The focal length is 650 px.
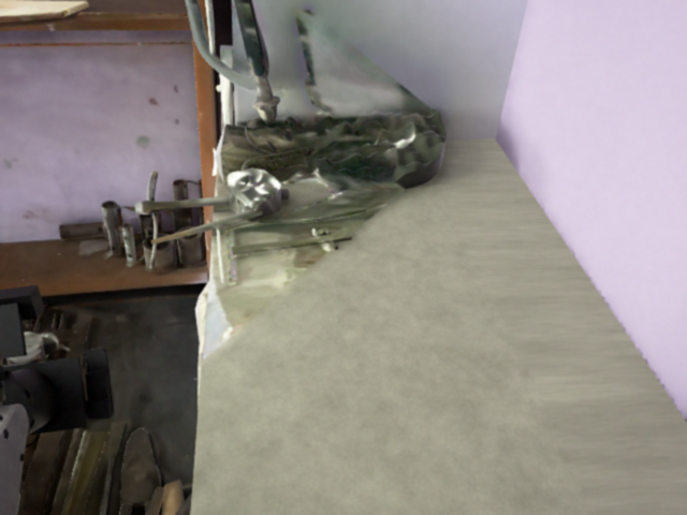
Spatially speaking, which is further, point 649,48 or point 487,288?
point 487,288

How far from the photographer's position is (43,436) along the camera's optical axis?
861 mm

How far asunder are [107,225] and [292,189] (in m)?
0.41

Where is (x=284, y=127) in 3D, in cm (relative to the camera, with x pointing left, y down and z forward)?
(7.1, -15.8, 78.3)

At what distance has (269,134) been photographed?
2.500 feet

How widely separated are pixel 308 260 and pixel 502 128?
1.242ft

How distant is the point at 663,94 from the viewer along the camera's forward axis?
1.715 feet

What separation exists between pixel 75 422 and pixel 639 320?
1.690ft

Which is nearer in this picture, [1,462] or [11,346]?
[1,462]

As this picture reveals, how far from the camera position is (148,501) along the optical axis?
2.597 ft

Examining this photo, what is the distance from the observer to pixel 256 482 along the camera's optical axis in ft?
1.40

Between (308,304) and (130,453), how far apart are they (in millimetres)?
427

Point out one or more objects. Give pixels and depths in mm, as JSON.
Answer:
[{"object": "olive slab", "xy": [74, 504], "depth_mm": 786}]

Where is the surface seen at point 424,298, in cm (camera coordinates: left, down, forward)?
(-7.4, 3.8, 59.2)

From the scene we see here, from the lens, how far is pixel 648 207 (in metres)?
0.54

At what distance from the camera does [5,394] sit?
1.753 ft

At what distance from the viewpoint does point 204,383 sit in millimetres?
493

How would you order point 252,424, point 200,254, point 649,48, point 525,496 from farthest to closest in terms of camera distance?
point 200,254
point 649,48
point 252,424
point 525,496
